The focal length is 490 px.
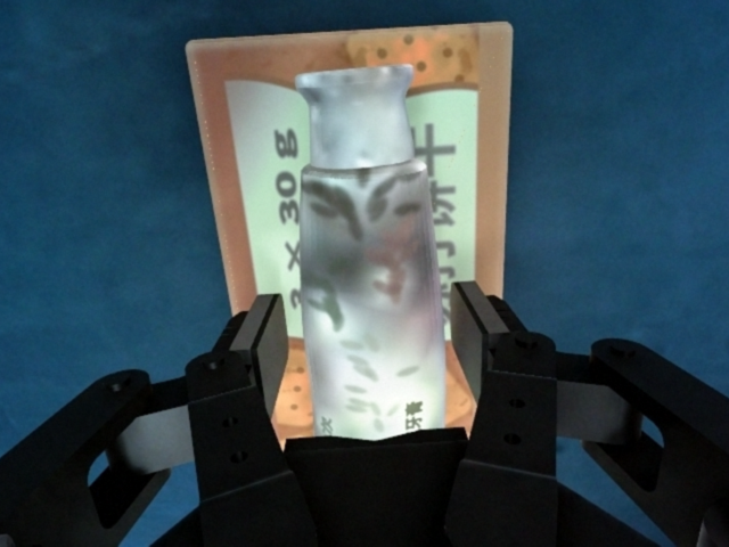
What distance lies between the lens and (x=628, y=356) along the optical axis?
0.323 feet

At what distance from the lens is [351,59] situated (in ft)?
0.438

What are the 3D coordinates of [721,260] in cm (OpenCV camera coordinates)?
(14.6, -0.5, 19.8)

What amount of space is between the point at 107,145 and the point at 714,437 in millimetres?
193

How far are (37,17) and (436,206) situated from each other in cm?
14.6

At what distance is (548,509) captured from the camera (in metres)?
0.056

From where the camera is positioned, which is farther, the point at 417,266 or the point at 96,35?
the point at 96,35

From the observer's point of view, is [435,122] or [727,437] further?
[435,122]

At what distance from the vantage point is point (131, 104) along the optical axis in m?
0.173

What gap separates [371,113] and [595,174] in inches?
4.44

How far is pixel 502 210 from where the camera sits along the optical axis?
14.9cm

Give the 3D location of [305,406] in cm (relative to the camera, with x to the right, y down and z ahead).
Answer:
(-2.1, 4.7, 17.2)

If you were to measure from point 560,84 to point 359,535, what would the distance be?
16.5 centimetres

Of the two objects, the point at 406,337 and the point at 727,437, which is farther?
the point at 406,337

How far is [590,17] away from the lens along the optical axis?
166mm

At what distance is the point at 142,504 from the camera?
10.0cm

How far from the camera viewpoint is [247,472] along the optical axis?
6.8 centimetres
